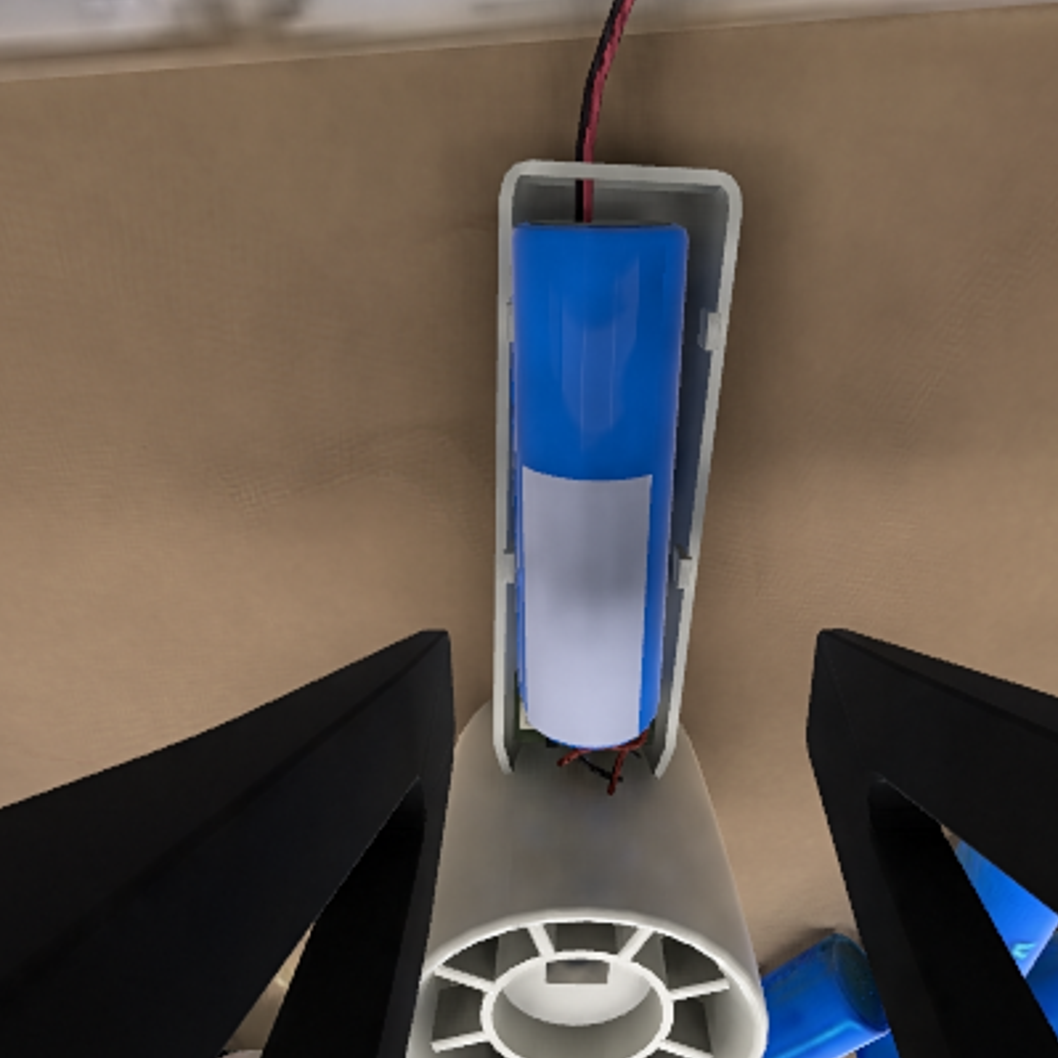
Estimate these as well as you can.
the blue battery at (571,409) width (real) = 2.2 cm
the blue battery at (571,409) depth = 8.4 cm
